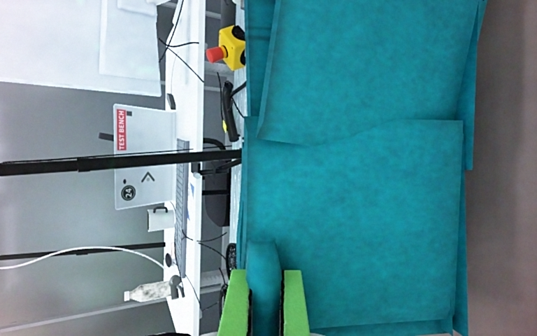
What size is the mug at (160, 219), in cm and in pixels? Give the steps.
True size ≈ 10.0 cm
Edges: (147, 219), (174, 219)
Size in pixels = 174 - 147 = 27 px
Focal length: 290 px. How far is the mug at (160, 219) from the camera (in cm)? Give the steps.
Distance = focal length × true size / size in pixels = 290 × 10.0 / 27 = 107.4 cm
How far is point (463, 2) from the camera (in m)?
0.112
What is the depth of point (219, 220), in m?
1.772
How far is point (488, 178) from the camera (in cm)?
14.2
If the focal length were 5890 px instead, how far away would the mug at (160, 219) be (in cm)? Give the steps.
Distance = focal length × true size / size in pixels = 5890 × 10.0 / 27 = 2181.5 cm
